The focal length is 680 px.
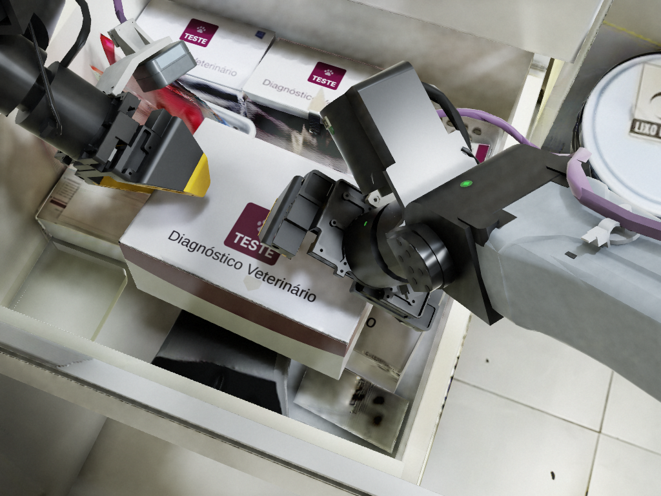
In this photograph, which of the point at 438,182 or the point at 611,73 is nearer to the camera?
the point at 438,182

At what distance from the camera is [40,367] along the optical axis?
0.541 metres

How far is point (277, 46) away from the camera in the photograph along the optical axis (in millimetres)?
806

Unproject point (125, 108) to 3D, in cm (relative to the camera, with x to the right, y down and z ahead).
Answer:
(-15.4, -10.5, 50.8)

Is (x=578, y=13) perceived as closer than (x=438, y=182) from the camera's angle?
No

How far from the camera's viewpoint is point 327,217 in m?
0.487

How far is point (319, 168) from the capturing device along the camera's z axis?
0.617 meters

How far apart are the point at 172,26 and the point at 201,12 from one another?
0.040 m

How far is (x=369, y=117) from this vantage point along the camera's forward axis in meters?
0.374

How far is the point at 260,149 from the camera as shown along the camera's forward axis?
24.54 inches

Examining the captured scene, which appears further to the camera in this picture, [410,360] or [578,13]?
[410,360]

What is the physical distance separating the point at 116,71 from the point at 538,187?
37.1 cm

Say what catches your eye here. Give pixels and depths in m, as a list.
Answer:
- flat packet [322, 394]: 0.704 m

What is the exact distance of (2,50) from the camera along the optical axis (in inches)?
18.44

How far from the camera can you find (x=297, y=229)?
0.500m

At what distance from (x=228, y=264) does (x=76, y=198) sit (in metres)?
0.287

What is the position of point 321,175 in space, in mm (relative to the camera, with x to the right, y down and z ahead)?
(-6, -53, 502)

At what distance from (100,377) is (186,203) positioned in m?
0.166
